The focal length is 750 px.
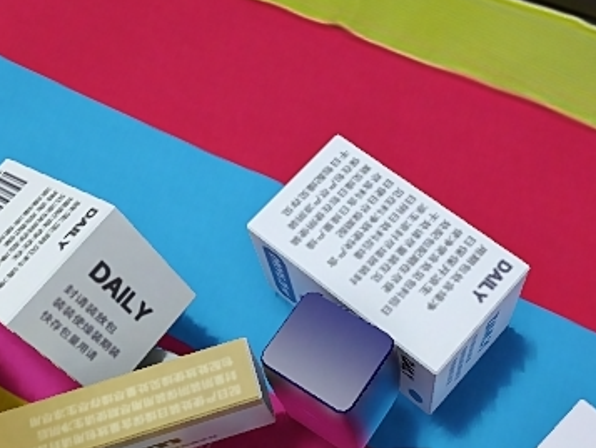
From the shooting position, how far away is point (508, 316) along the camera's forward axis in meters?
0.221

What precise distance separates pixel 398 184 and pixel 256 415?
0.247ft

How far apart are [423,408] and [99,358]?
0.312 feet

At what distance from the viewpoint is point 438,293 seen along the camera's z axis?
0.196m

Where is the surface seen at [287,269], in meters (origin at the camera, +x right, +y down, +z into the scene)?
(-0.003, 0.014, 0.215)

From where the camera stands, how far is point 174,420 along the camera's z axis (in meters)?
0.179

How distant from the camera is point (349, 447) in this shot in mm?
205

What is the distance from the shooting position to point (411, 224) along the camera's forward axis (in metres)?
0.207

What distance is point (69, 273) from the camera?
0.187m

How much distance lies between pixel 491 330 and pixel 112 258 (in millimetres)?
106

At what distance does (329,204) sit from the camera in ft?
0.698

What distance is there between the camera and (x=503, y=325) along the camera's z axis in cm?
22.3

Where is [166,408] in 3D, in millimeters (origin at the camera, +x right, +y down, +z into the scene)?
(-32, 46, 181)
